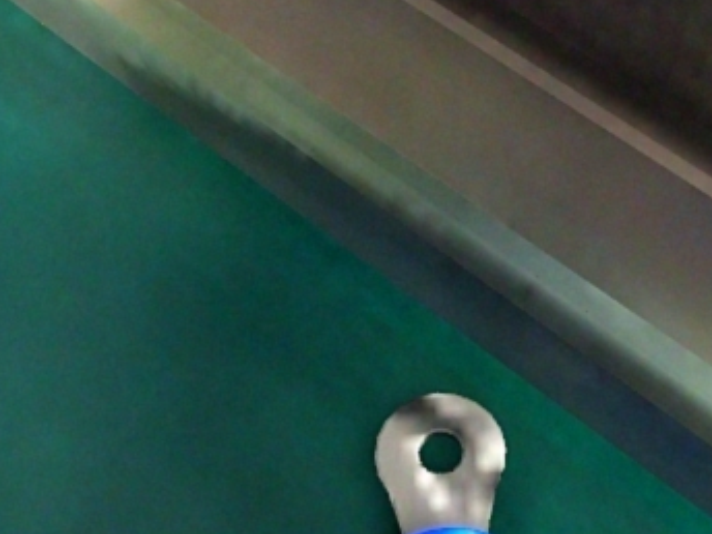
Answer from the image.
Operator: What depth does the camera see the spot at pixel <69, 234> at? Report lengths in meters.
Robot: 0.159 m
Operator: What depth does the camera see the spot at pixel <23, 338> at? Report lengths in meters.
Robot: 0.153 m
Operator: What depth does the camera see the spot at pixel <582, 396> at? Report lengths in meters.
Robot: 0.138 m
Operator: What depth does the camera see the spot at pixel <549, 73> at? Report lengths in meters.
Robot: 0.111 m
Operator: What depth does the camera see the spot at pixel <222, 357> at? Report lengths in meters.
Robot: 0.150 m
Operator: What depth does the camera see the spot at pixel <170, 441> at? Report lengths in meters.
Robot: 0.146 m
Operator: Compute the depth of the spot at pixel <470, 439> in camera coordinates. Report lengths in meters.
Robot: 0.141 m
